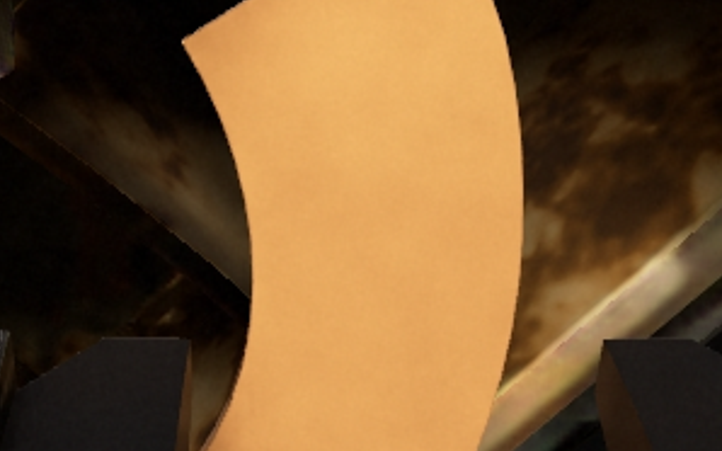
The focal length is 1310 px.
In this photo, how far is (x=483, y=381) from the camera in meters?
0.148

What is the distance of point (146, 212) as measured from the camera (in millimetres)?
150

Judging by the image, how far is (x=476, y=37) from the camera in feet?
0.458

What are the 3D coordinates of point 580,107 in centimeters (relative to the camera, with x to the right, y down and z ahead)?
(3.3, -1.8, 20.0)

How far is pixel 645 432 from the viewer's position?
12.2 cm

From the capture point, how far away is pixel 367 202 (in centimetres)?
14.3

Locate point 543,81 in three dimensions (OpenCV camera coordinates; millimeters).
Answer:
(30, -24, 220)

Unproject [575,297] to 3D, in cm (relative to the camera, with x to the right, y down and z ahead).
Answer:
(2.5, 0.8, 15.7)

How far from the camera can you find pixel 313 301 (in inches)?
5.72

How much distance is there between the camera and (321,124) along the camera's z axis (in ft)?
0.462

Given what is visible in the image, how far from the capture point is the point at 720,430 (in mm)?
122

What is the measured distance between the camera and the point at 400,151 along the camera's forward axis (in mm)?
142
